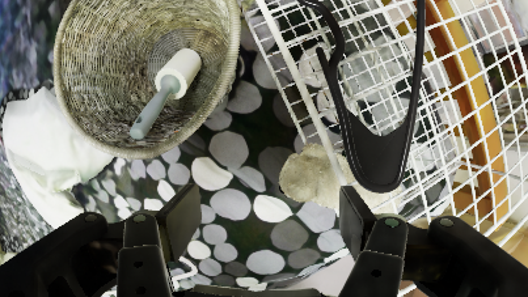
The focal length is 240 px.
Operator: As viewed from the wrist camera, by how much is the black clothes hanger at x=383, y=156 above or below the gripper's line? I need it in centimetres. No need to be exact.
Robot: The black clothes hanger at x=383, y=156 is 1 centimeter up.
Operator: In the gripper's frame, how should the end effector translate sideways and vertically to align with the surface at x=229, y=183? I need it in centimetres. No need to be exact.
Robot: Go 10 centimeters left and 14 centimeters down.
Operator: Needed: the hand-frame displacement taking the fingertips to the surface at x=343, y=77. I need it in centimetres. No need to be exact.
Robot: 5 centimeters right, 6 centimeters up and 5 centimeters forward.
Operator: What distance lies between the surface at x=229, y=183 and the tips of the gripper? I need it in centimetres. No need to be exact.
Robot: 40 centimeters away.
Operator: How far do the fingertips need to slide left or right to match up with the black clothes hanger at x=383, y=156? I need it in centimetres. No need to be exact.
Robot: My estimate is 8 centimeters right.
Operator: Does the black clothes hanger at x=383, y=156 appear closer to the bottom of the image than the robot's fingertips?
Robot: No.
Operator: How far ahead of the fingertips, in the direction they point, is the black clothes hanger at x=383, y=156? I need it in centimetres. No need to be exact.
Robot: The black clothes hanger at x=383, y=156 is 4 centimeters ahead.
